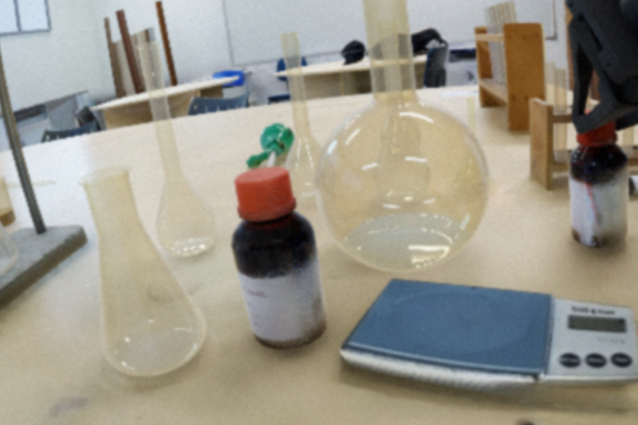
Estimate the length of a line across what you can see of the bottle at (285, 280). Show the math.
Actual size ≈ 4.4 cm
Opposite edges: (242, 288), (321, 275)
Size in pixels = √((321 - 242)² + (288 - 275)²) = 80 px
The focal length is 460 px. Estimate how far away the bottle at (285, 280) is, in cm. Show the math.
Depth = focal length × actual size / size in pixels = 460 × 4.4 / 80 = 25.3 cm
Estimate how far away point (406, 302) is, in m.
0.257
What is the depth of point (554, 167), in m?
0.420
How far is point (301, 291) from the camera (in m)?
0.242
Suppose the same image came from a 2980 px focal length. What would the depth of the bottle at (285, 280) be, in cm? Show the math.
Depth = focal length × actual size / size in pixels = 2980 × 4.4 / 80 = 163.9 cm
